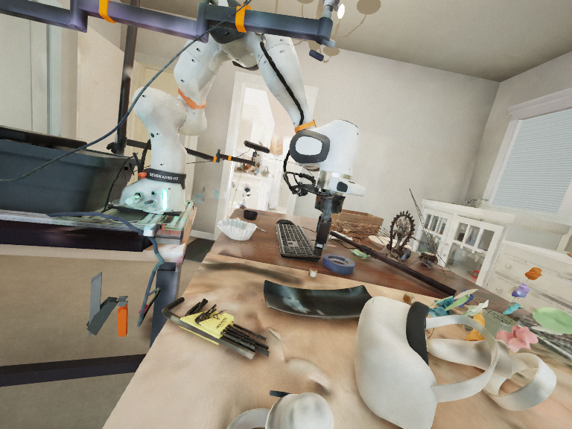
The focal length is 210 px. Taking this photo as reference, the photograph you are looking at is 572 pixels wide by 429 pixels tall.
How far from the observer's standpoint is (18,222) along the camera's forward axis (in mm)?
472

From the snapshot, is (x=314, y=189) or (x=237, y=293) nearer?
(x=237, y=293)

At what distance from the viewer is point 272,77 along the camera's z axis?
0.562 metres

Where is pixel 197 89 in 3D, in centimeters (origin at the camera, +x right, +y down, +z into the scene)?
(-28.0, -39.8, 67.9)

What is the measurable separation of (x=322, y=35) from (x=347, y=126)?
8.81 inches

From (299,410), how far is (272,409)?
0.075 meters

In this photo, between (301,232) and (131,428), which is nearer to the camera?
(131,428)

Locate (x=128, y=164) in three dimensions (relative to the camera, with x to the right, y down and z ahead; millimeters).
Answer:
(-563, -180, 765)

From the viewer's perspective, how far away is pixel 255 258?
686 mm

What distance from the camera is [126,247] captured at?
1.688 ft

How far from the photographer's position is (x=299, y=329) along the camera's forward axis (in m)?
0.394

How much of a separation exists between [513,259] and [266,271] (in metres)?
2.062

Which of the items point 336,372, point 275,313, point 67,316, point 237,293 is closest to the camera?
point 336,372

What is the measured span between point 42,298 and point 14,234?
1.417 metres

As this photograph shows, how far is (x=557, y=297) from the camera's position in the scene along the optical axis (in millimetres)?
1338

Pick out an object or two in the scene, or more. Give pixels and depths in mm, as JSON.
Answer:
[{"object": "white vr headset", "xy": [398, 351], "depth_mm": 266}, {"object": "curved black tray", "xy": [275, 300], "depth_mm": 440}, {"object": "spiky dark sculpture", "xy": [399, 226], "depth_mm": 874}, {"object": "black keyboard", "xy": [297, 250], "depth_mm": 772}]

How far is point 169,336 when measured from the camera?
0.325 meters

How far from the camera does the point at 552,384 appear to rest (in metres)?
0.274
